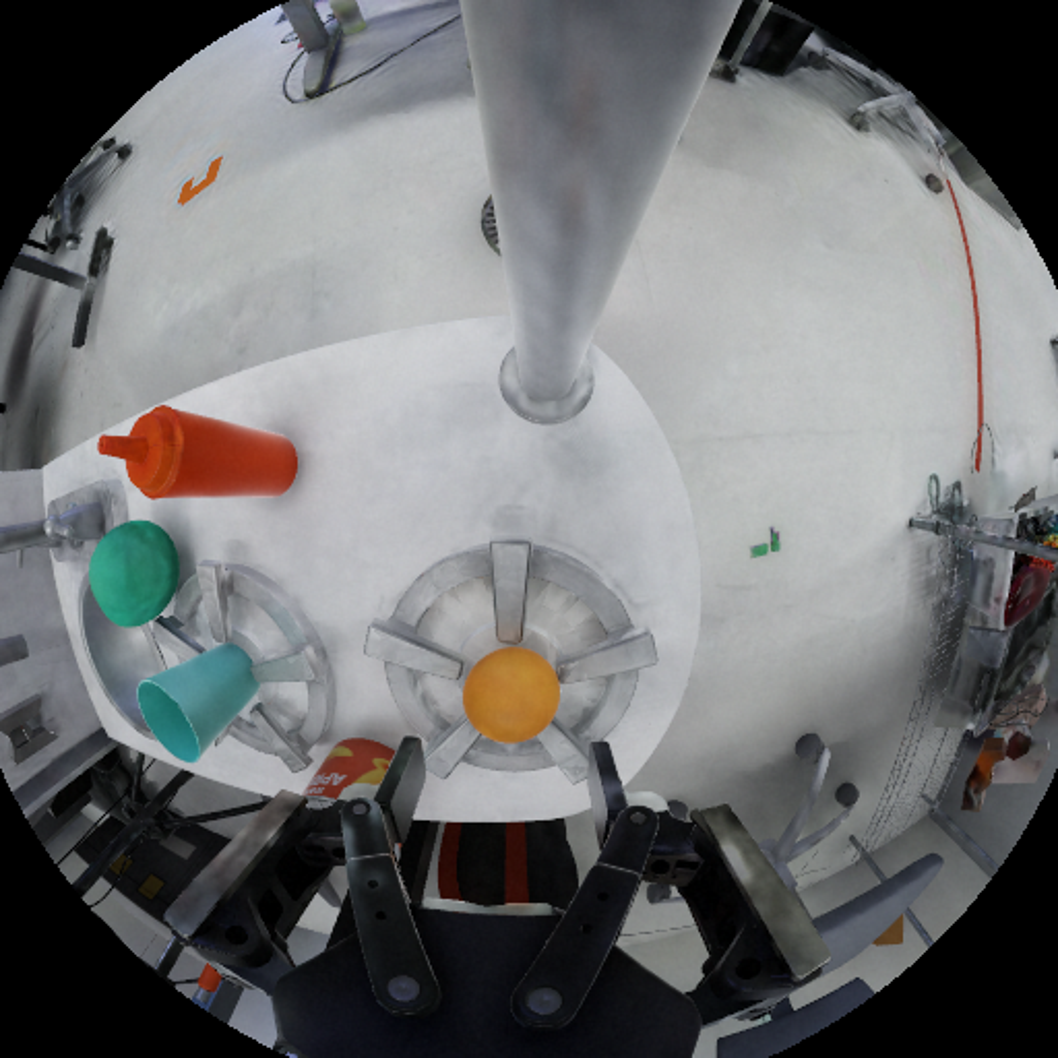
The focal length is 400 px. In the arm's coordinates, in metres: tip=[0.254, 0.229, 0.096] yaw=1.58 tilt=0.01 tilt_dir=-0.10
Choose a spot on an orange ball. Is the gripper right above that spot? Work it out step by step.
Orange ball: at (496, 687)
Spot straight below the gripper: (509, 736)
Offset right in the image ≈ -0.005 m
Offset up in the image ≈ 0.021 m
Image right, in the arm's axes = (cos(yaw), sin(yaw)) = (cos(1.58), sin(1.58)) = (-0.009, 1.000)
Image up, in the arm's axes = (-sin(yaw), cos(yaw)) = (-1.000, -0.009)
Move = offset right × image right + offset up × image up = -0.005 × (-0.009, 1.000) + 0.021 × (-1.000, -0.009) = (-0.021, -0.005) m
New position = tip + move = (0.254, 0.229) + (-0.021, -0.005) = (0.233, 0.224) m
Distance to move = √((-0.021)² + (-0.005)²) = 0.022 m
Lined up (within 0.02 m)? 0.022 ≥ 0.02, so no
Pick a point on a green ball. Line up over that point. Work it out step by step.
Green ball: at (149, 554)
Spot straight below the gripper: (509, 736)
Offset right in the image ≈ -0.211 m
Offset up in the image ≈ 0.066 m
Image right, in the arm's axes = (cos(yaw), sin(yaw)) = (cos(1.58), sin(1.58)) = (-0.009, 1.000)
Image up, in the arm's axes = (-sin(yaw), cos(yaw)) = (-1.000, -0.009)
Move = offset right × image right + offset up × image up = -0.211 × (-0.009, 1.000) + 0.066 × (-1.000, -0.009) = (-0.064, -0.212) m
New position = tip + move = (0.254, 0.229) + (-0.064, -0.212) = (0.190, 0.017) m
Distance to move = √((-0.064)² + (-0.212)²) = 0.221 m
Lined up before moving (within 0.02 m)? 0.221 ≥ 0.02, so no
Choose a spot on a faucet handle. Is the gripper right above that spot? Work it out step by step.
Faucet handle: at (89, 519)
Spot straight below the gripper: (509, 736)
Offset right in the image ≈ -0.304 m
Offset up in the image ≈ 0.087 m
Image right, in the arm's axes = (cos(yaw), sin(yaw)) = (cos(1.58), sin(1.58)) = (-0.009, 1.000)
Image up, in the arm's axes = (-sin(yaw), cos(yaw)) = (-1.000, -0.009)
Move = offset right × image right + offset up × image up = -0.304 × (-0.009, 1.000) + 0.087 × (-1.000, -0.009) = (-0.084, -0.305) m
New position = tip + move = (0.254, 0.229) + (-0.084, -0.305) = (0.170, -0.076) m
Distance to move = √((-0.084)² + (-0.305)²) = 0.316 m
Lined up (within 0.02 m)? 0.316 ≥ 0.02, so no
